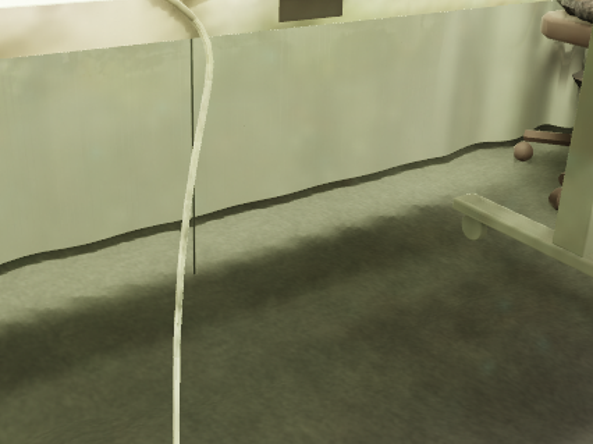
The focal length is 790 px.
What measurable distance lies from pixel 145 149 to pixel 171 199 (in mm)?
147

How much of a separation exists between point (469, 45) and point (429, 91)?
7.46 inches

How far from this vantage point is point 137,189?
1821 mm

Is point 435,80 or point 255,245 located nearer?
point 255,245

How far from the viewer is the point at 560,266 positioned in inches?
71.20

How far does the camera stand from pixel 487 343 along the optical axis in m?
1.516

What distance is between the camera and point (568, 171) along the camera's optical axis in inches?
63.37

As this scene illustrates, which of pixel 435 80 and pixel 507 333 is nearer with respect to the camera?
pixel 507 333

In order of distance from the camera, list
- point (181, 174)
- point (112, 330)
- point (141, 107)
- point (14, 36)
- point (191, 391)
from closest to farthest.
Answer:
1. point (14, 36)
2. point (191, 391)
3. point (112, 330)
4. point (141, 107)
5. point (181, 174)

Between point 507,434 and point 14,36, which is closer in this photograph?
point 14,36

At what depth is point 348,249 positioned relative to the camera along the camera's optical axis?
1853 mm

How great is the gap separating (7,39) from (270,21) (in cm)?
15.9

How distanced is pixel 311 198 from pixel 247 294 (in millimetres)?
530

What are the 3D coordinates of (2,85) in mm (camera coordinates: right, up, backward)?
(-577, 268, -1563)

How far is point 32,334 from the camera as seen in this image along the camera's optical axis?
1.499 m

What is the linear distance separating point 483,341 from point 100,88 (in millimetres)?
939

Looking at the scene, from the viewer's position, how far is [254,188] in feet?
6.603

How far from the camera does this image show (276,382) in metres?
1.388

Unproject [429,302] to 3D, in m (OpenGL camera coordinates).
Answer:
(0.277, -0.168, -1.646)

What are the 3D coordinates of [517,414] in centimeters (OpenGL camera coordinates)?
(37.1, -32.3, -132.6)

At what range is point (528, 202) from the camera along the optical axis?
7.016ft

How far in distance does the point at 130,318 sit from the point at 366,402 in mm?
510

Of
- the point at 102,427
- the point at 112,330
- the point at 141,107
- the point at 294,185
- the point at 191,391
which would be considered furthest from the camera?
the point at 294,185
